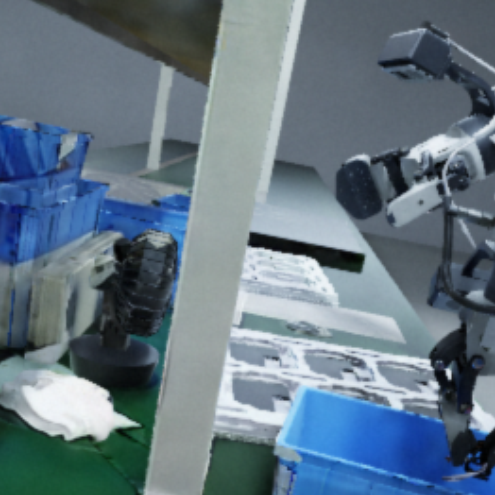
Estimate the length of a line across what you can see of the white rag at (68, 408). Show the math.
Physical size ≈ 9.9 cm
Edges: (0, 391), (114, 420)
Size in the image = √((114 − 0)² + (420 − 391)²) = 118 px
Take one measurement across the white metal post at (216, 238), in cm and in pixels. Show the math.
Physical size ≈ 4.1 cm
Edges: (185, 233), (247, 244)
Size in the image = √((247 − 185)² + (244 − 233)²) = 63 px
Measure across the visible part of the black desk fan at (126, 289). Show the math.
Physical size ≈ 14.9 cm
Edges: (106, 386), (138, 234)
Size in the image = √((138 − 106)² + (386 − 234)²) = 155 px
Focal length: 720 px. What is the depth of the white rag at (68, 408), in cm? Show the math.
Depth = focal length × physical size / size in the image = 720 × 9.9 / 118 = 60.4 cm
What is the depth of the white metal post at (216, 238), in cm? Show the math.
Depth = focal length × physical size / size in the image = 720 × 4.1 / 63 = 46.9 cm
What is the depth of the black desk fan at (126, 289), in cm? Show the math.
Depth = focal length × physical size / size in the image = 720 × 14.9 / 155 = 69.2 cm
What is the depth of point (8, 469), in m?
0.52
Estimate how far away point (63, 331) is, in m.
0.72
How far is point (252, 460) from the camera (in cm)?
60.0
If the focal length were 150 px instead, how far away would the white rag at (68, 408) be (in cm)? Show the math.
Depth = focal length × physical size / size in the image = 150 × 9.9 / 118 = 12.6 cm
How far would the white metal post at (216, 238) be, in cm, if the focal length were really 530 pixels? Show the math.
Depth = focal length × physical size / size in the image = 530 × 4.1 / 63 = 34.5 cm
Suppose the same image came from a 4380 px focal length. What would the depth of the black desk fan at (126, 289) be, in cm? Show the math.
Depth = focal length × physical size / size in the image = 4380 × 14.9 / 155 = 421.0 cm
